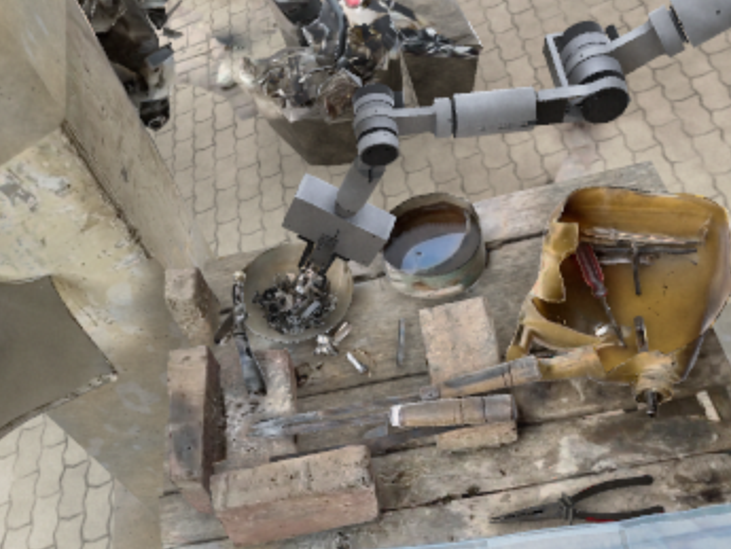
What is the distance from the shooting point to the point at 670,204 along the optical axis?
45.80 inches

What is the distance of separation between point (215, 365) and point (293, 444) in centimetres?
18.4

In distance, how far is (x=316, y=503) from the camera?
98.2 centimetres

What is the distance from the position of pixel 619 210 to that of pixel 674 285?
13.0 cm

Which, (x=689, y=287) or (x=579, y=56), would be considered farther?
(x=689, y=287)

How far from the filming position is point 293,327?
125.2 centimetres

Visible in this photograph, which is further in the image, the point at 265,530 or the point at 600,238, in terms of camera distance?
the point at 600,238

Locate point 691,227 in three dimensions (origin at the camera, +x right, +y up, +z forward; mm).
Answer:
(460, 62, 1201)

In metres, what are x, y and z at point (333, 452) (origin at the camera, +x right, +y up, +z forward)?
(-0.041, -0.227, 1.002)

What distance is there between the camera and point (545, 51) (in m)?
1.11

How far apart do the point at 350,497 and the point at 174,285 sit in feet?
1.51

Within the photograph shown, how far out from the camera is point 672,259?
3.913ft

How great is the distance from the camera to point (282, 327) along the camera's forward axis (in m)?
1.27

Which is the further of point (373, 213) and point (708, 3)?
point (373, 213)

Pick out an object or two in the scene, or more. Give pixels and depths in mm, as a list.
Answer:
- brick (229,444): 1087 mm
- round metal pot (441,268): 1232 mm
- yellow cut open container (691,289): 1156 mm

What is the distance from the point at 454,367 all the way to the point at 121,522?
1.29 metres

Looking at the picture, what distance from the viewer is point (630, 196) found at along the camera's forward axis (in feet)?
3.83

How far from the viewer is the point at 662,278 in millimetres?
1177
